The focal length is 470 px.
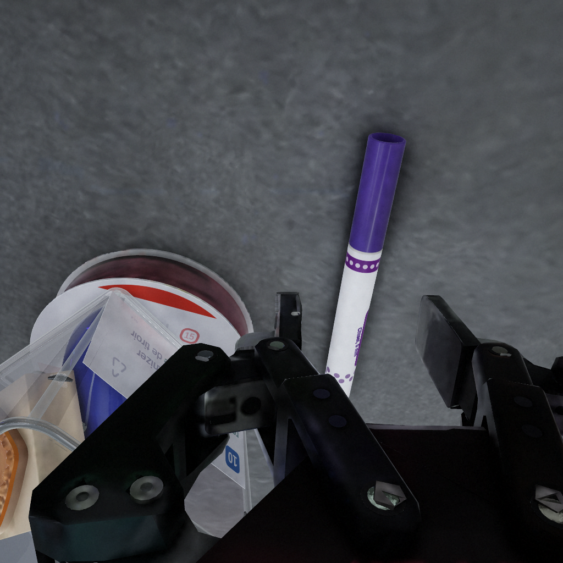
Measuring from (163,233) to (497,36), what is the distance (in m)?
0.148

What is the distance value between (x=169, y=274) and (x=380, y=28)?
123 mm

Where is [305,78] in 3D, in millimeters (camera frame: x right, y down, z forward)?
(9, -73, 171)

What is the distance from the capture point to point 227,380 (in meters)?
0.118

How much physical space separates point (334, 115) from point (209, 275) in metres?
0.088

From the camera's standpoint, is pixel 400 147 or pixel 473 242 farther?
pixel 473 242

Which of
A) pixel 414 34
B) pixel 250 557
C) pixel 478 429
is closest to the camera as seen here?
pixel 250 557

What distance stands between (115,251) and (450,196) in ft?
0.478

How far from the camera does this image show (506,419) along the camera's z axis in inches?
3.64

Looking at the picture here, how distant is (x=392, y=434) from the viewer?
9.9 centimetres

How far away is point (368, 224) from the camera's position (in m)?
0.187

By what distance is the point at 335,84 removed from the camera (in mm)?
172

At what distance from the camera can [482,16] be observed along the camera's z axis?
0.526 feet

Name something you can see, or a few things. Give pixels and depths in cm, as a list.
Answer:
- white marker [358, 281]: 20.2 cm

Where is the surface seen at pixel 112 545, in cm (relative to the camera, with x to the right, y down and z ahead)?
(-2.6, 4.1, 7.4)

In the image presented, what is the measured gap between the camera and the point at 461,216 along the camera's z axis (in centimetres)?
20.0

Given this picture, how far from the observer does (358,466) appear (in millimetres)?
79

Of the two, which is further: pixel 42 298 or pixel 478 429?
pixel 42 298
